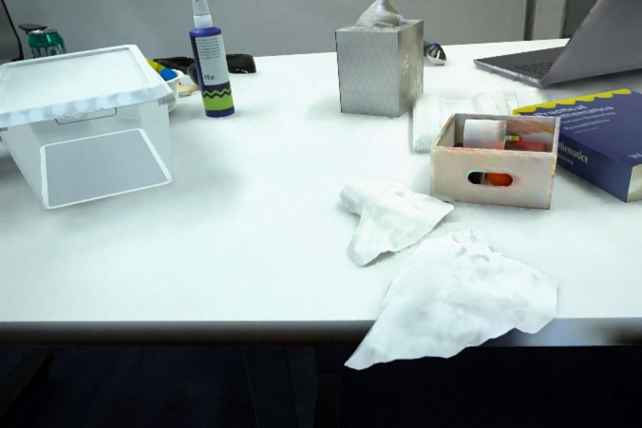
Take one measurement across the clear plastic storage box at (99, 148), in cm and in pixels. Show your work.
True size ≈ 17.2 cm
Edge pixels: (26, 180), (168, 119)
Size in pixels = √((168 − 26)² + (180 − 119)²) = 155 px
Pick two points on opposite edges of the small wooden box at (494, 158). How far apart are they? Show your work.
True size ≈ 13.0 cm
Edge pixels: (430, 153), (555, 163)
Size in pixels = √((555 − 430)² + (163 − 153)²) = 125 px
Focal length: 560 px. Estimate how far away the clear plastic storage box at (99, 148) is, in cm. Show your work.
Depth = focal length × true size ÷ size in pixels = 560 × 17.2 ÷ 155 = 62.1 cm
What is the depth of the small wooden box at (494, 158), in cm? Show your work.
Depth = focal length × true size ÷ size in pixels = 560 × 13.0 ÷ 125 = 58.2 cm
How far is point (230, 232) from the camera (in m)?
0.597
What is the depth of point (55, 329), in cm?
47.8
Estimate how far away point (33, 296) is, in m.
0.508
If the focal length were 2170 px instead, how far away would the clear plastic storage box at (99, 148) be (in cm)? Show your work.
Depth = focal length × true size ÷ size in pixels = 2170 × 17.2 ÷ 155 = 240.8 cm
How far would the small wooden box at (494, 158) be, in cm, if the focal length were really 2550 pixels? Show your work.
Depth = focal length × true size ÷ size in pixels = 2550 × 13.0 ÷ 125 = 265.2 cm
